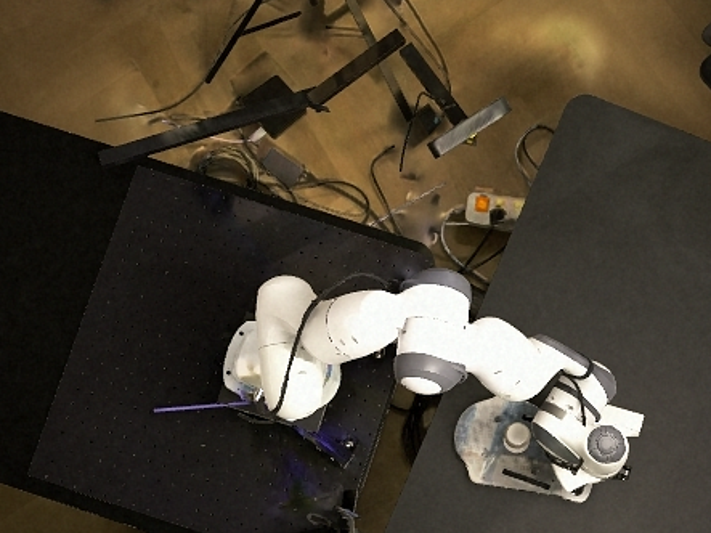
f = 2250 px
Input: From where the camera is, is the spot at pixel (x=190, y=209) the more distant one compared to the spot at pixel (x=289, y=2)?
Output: No.
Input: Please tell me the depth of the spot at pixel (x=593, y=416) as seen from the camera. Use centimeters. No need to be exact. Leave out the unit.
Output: 403
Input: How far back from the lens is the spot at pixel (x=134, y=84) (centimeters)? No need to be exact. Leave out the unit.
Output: 529
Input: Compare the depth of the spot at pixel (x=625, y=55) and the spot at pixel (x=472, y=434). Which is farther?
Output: spot at pixel (x=625, y=55)
